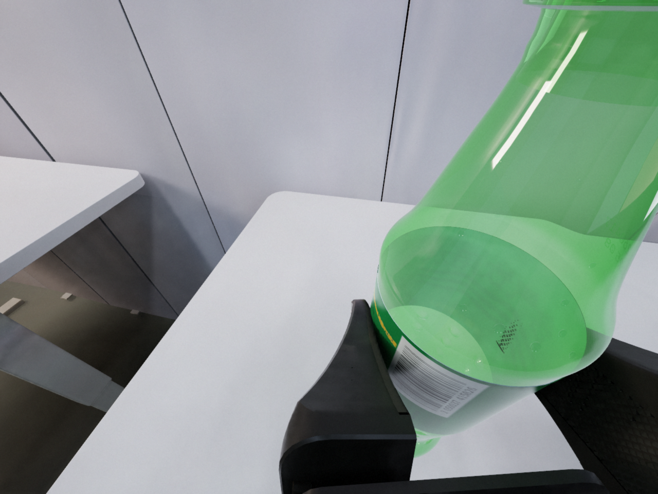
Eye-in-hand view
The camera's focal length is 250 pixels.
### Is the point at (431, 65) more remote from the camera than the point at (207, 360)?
Yes

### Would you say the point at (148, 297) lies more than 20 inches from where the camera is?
Yes

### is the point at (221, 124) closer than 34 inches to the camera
Yes

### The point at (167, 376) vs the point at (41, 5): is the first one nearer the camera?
Yes

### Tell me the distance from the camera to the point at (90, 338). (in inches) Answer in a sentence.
Looking through the camera, the point at (90, 338) is about 42.7 inches away.

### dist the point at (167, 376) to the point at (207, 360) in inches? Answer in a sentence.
The point at (207, 360) lies at a distance from the point at (167, 376) of about 1.5 inches.

